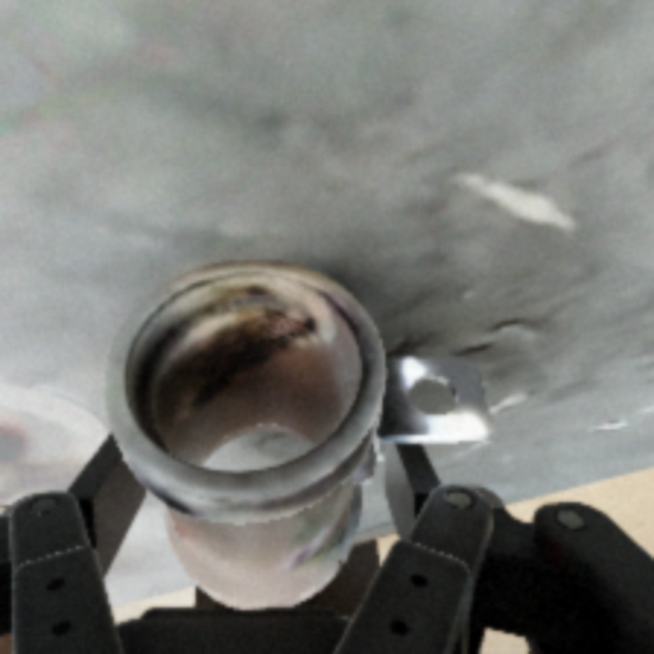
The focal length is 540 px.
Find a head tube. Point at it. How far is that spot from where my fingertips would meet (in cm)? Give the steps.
Where the fingertips would meet: at (266, 444), depth ≈ 15.7 cm
Head tube: at (278, 348), depth ≈ 14.3 cm
Ahead = object depth - fingertip depth = 14.3 - 15.7 = -1.4 cm
Right of the fingertips ≈ 0.4 cm
Down from the fingertips ≈ -3.0 cm
Distance = sqrt(ahead^2 + right^2 + down^2) = sqrt((-1.4)^2 + 0.4^2 + (-3.0)^2) = 3.3 cm
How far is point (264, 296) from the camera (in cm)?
13.3
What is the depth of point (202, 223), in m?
0.121
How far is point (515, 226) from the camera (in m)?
0.122
